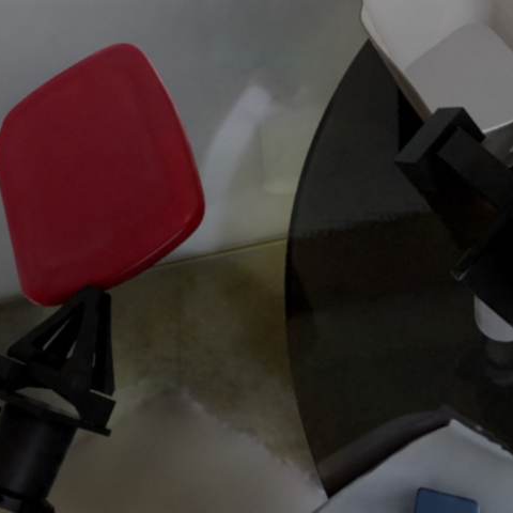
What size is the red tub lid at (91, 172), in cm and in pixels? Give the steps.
Actual span ≈ 17.5 cm
Endpoints: (2, 201), (189, 142)
Span in pixels = √((189 - 2)² + (201 - 142)²) = 196 px
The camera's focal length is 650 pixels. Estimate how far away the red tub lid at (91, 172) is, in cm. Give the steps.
Distance from the camera = focal length × actual span / span in pixels = 650 × 17.5 / 196 = 58.0 cm
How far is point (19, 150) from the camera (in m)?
0.588
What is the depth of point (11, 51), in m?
0.974
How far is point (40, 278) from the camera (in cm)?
52.7
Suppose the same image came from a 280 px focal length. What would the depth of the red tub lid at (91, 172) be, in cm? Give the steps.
Distance from the camera = focal length × actual span / span in pixels = 280 × 17.5 / 196 = 25.0 cm
